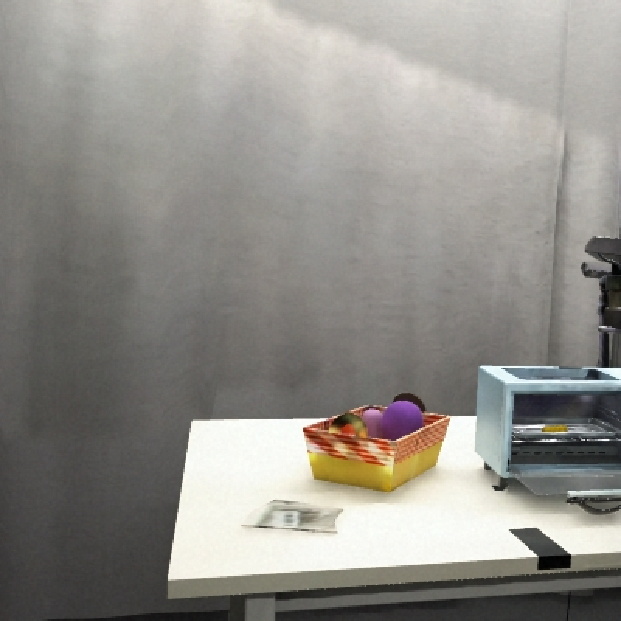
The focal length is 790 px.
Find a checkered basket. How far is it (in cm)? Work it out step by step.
Pixel: (419, 446)
Edges: (312, 471), (448, 424)
Size in the image = sqrt((448 - 312)**2 + (471 - 424)**2) = 144 px
True size ~ 29.1 cm
Depth = focal length * true size / size in the image = 790 * 29.1 / 144 = 159.6 cm
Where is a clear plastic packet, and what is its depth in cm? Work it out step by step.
Pixel: (287, 511)
Edges: (250, 512), (335, 518)
Size in the image = sqrt((335 - 250)**2 + (518 - 512)**2) = 85 px
True size ~ 13.7 cm
Depth = focal length * true size / size in the image = 790 * 13.7 / 85 = 127.3 cm
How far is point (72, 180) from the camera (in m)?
2.22
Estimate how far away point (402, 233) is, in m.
2.48
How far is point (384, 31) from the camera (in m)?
2.38
